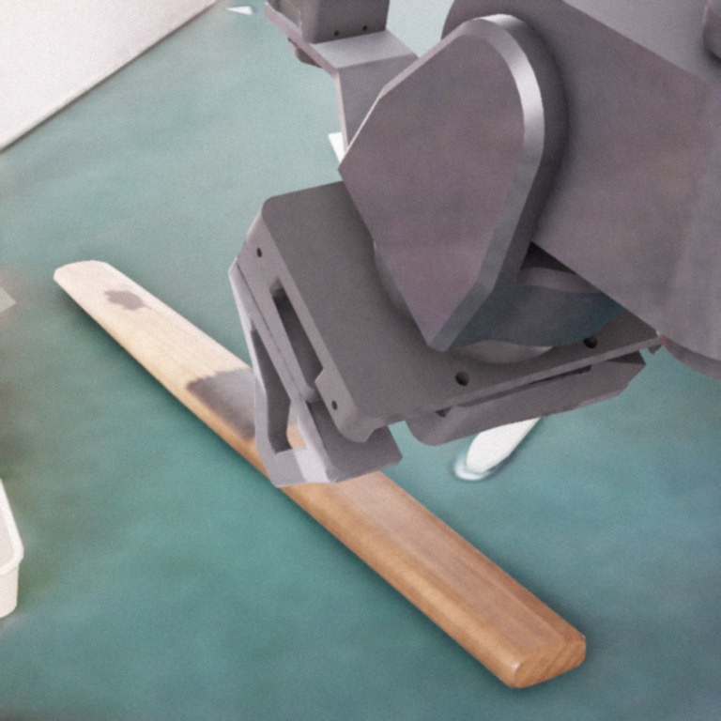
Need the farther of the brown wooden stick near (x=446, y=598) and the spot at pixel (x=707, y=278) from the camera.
The brown wooden stick near (x=446, y=598)
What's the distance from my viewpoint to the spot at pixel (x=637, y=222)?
438 millimetres
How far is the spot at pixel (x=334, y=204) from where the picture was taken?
538 millimetres
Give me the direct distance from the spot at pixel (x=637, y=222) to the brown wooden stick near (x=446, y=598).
179 millimetres
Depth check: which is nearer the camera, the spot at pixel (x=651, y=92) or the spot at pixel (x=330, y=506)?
The spot at pixel (x=651, y=92)
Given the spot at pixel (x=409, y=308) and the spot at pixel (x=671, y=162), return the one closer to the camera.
The spot at pixel (x=671, y=162)
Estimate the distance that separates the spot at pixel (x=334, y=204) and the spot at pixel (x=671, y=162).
133 millimetres
